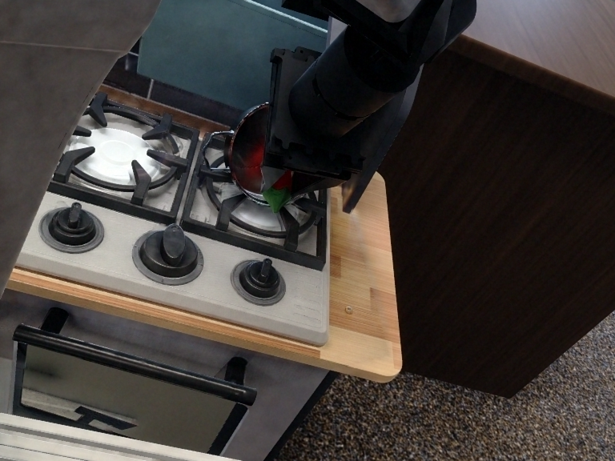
Q1. Looking at this photo, is the stove knob at pixel (83, 228) farther from the camera than point (511, 6)? Return a boolean.
A1. False

Q2. I'm wondering how far the stove knob at pixel (83, 228) is from point (542, 115).
A2. 62.1 cm.

Q3. What's farther from the viewpoint: point (480, 450) or point (21, 90)?
A3. Point (480, 450).

Q4. Which is farther out, point (500, 296) or point (542, 115)?
A4. Point (500, 296).

Q5. how far away is point (395, 283) from the camera in this shot
A5. 107.3 cm.

Q6. From this vantage point, how far off is point (523, 418)?
A6. 129.0 cm.

